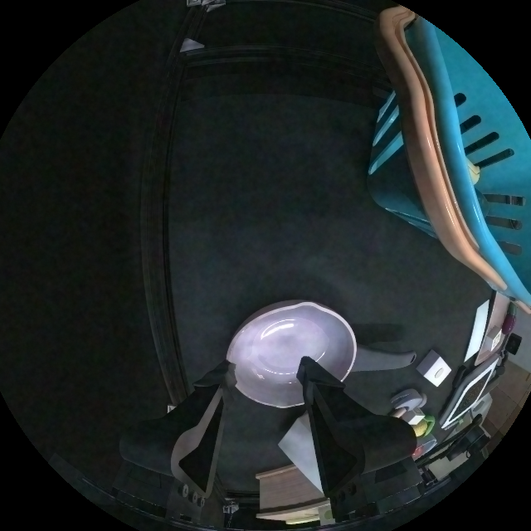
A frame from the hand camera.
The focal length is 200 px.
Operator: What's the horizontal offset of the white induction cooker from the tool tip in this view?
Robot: Approximately 379 mm right.
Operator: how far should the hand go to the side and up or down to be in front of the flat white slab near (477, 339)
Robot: Move the gripper 384 mm right and 91 mm down.
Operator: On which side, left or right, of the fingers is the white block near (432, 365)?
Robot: My answer: right.
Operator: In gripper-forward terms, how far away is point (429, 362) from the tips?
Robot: Estimated 65 mm.
